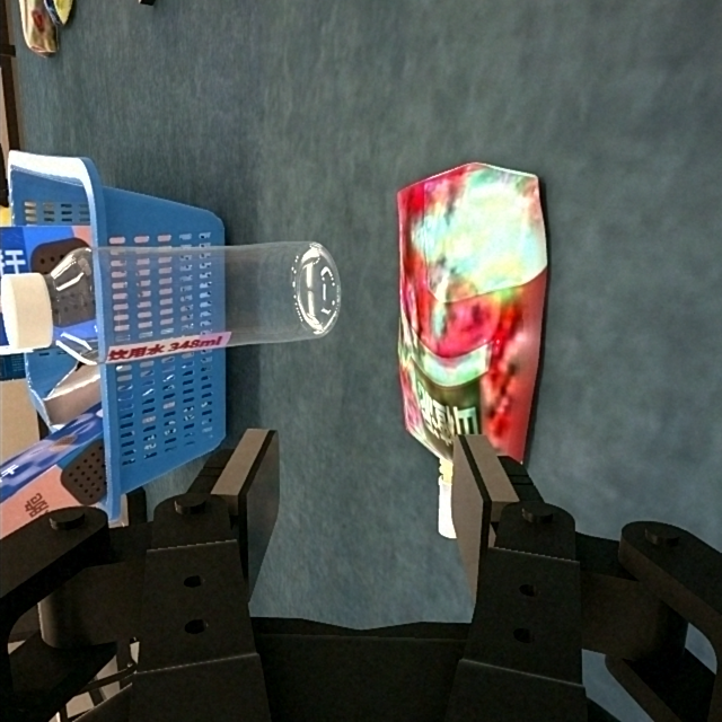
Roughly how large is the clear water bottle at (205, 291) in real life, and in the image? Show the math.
Actual size ≈ 15.1 cm
Edge pixels: (52, 311), (338, 275)
Size in pixels = √((338 − 52)² + (311 − 275)²) = 288 px
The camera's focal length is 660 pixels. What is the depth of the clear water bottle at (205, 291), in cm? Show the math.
Distance from the camera = focal length × actual size / size in pixels = 660 × 15.1 / 288 = 34.6 cm
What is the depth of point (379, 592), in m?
0.394
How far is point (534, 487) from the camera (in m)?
0.133
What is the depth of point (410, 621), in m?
0.371
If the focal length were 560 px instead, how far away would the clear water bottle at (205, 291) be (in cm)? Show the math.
Distance from the camera = focal length × actual size / size in pixels = 560 × 15.1 / 288 = 29.4 cm
